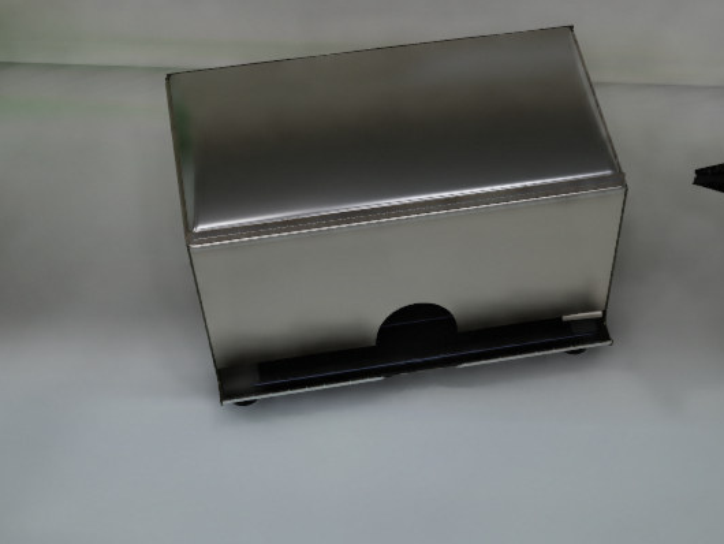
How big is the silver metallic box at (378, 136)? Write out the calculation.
True size ≈ 23.4 cm
Edges: (175, 164), (600, 107)
Apparent size = √((600 - 175)² + (164 - 107)²) = 429 px
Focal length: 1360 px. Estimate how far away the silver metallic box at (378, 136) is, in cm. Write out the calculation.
Distance from the camera = focal length × true size / apparent size = 1360 × 23.4 / 429 = 74.2 cm
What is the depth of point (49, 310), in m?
0.871
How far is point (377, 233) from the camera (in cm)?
73.4
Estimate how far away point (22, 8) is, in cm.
95.1
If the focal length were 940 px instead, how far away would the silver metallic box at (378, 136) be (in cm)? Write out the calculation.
Distance from the camera = focal length × true size / apparent size = 940 × 23.4 / 429 = 51.3 cm
